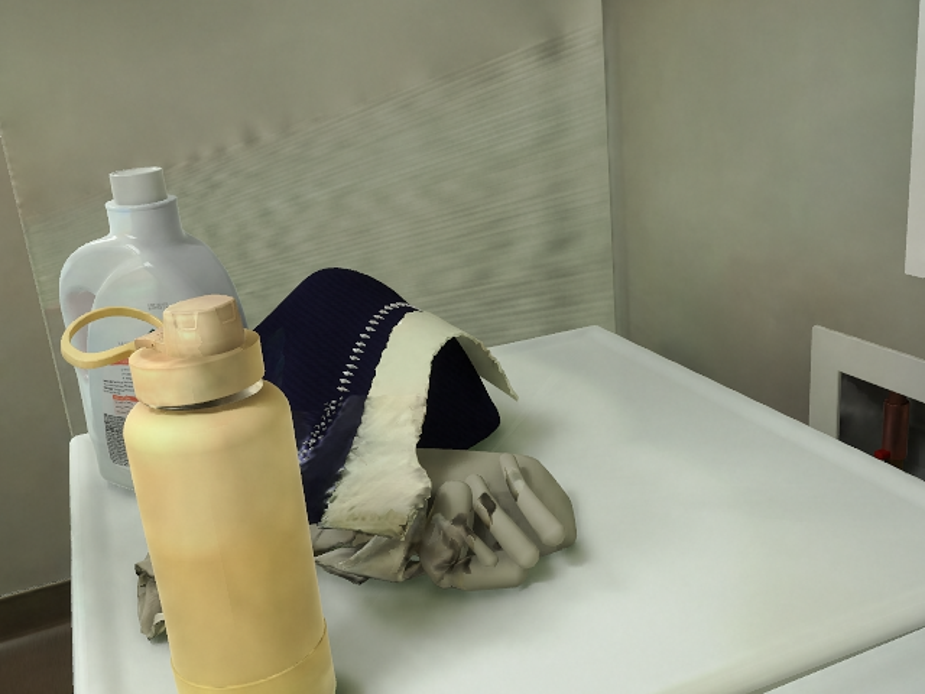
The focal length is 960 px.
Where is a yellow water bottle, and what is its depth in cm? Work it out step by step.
Pixel: (240, 560)
Opposite edges: (150, 560), (310, 534)
Size in the image = √((310 - 150)² + (560 - 534)²) = 162 px
Physical size ≈ 9.0 cm
Distance = focal length × physical size / size in the image = 960 × 9.0 / 162 = 53.3 cm
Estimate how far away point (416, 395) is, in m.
0.759
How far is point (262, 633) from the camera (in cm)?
54.3
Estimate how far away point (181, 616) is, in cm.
54.2
